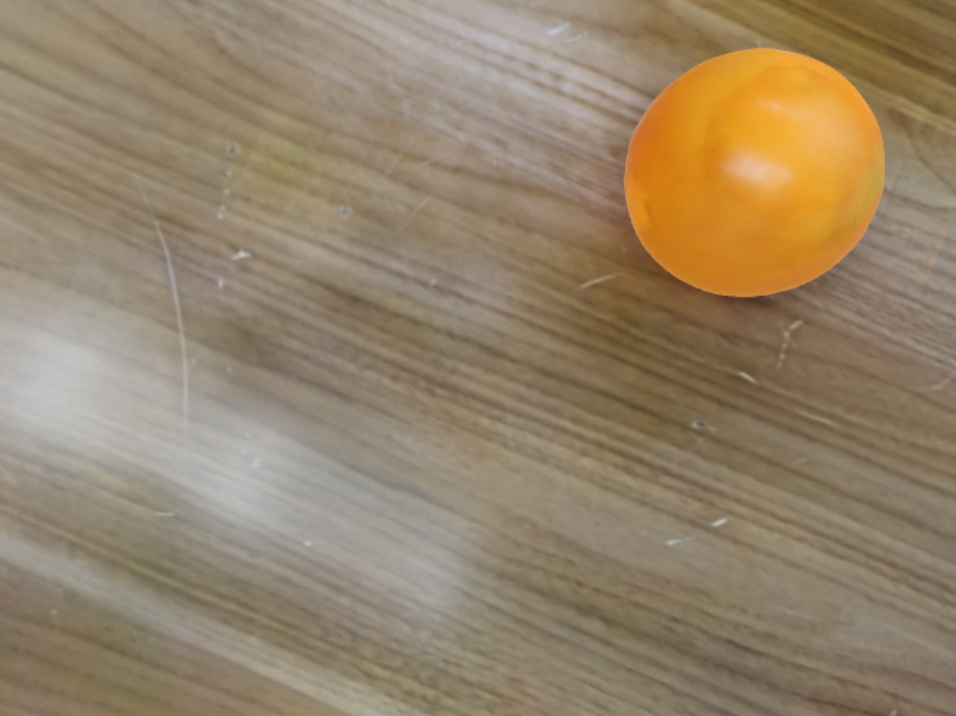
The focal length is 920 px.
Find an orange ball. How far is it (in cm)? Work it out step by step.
Position in the image: (773, 193)
Edges: (667, 86), (841, 260)
Size in the image = √((841 - 667)² + (260 - 86)²) = 246 px
Real size ≈ 7.4 cm
Depth = focal length × real size / size in the image = 920 × 7.4 / 246 = 27.7 cm
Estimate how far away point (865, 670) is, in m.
0.332
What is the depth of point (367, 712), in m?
0.324
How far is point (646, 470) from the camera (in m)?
0.330
